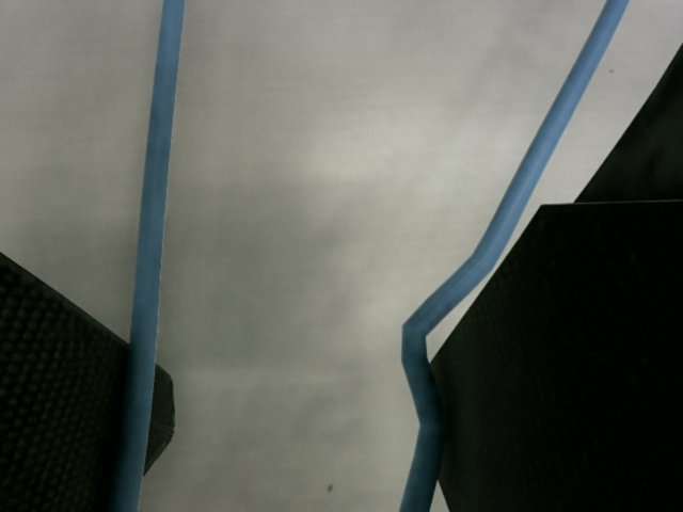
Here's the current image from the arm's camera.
What is the true 3D distance from the spot at <410, 13> to the empty blue hanger @ <520, 187> in inches?
3.6 in
Judging from the image, how far is the spot at <146, 301> from the spot at <537, 299> in inches?
2.4 in
Estimate the distance that separates the spot at <446, 485> and the spot at <21, 11>. I need it in inches.
6.7 in
How far are the spot at <284, 350> and the spot at <411, 38> from each other in inches?
4.2 in
